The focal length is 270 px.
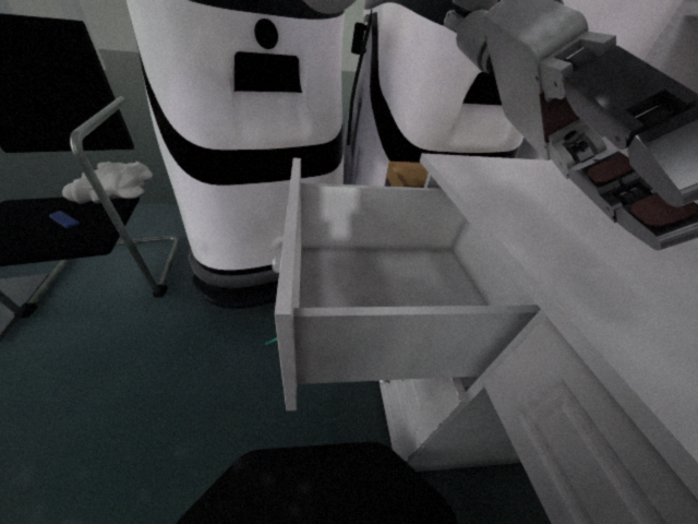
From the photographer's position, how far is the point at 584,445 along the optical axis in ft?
0.819

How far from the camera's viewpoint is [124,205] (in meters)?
1.036

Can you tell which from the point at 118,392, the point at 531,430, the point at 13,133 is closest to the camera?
the point at 531,430

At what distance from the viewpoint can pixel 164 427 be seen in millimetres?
770

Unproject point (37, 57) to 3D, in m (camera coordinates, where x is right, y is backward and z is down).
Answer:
(-1.012, -0.816, -0.662)

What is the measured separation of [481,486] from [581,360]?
0.764 m

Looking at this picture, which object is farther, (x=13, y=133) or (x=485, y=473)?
(x=13, y=133)

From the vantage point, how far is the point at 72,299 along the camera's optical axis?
3.471 feet

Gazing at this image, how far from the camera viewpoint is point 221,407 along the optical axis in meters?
0.830

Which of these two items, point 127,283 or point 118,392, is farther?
point 127,283

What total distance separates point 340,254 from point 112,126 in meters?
1.092

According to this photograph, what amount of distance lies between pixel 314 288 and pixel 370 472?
386mm

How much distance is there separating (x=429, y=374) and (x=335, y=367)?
0.510ft

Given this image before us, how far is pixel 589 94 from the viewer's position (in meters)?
0.213

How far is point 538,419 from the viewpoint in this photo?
0.981 feet

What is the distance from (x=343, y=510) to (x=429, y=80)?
103.9 centimetres

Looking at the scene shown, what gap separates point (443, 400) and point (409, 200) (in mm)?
400

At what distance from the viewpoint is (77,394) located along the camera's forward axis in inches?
31.66

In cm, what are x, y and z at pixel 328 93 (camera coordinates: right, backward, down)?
(-6.2, -76.1, -48.3)

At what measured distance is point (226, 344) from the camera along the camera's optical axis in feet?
3.257

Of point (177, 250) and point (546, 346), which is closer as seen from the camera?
point (546, 346)

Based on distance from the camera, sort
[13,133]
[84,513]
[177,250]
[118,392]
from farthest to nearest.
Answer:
[177,250], [13,133], [118,392], [84,513]

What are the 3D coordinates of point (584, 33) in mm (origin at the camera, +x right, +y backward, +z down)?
(200, -238, -196)
